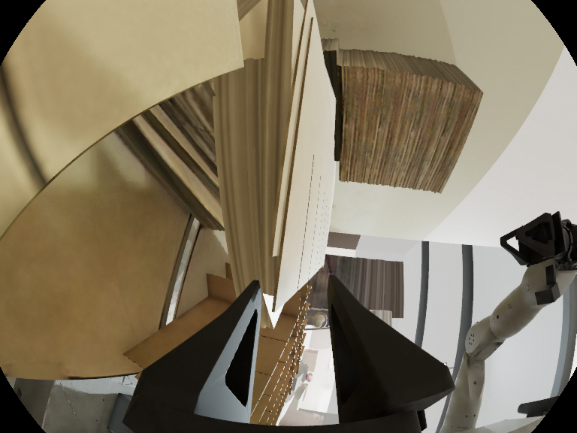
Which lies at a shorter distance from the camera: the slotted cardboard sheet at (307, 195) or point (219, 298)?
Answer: The slotted cardboard sheet at (307, 195)
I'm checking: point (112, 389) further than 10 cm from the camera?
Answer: Yes
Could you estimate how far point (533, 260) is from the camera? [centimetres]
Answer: Approximately 20.1 cm
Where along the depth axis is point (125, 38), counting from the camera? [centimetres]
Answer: Approximately 2.5 cm
